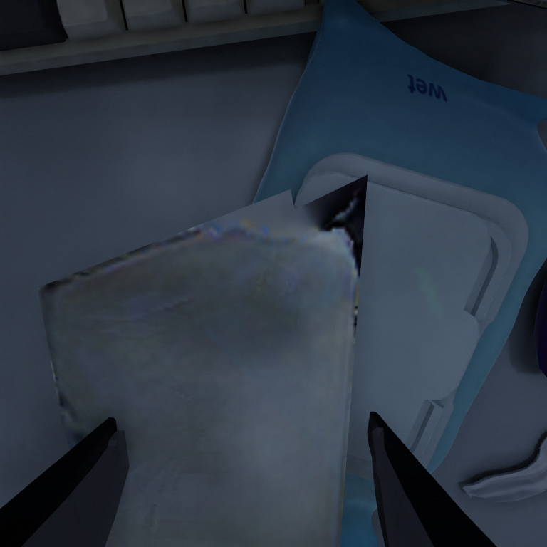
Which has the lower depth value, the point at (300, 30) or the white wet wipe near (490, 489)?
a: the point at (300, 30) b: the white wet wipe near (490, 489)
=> a
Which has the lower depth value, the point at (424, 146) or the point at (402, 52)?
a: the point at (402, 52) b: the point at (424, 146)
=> b
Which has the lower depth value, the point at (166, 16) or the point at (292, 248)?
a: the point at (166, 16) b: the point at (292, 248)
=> b
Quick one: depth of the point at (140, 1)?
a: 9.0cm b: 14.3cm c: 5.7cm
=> b
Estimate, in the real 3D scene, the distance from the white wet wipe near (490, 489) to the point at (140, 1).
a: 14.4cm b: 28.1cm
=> b
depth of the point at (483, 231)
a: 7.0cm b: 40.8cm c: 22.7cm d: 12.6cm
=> d
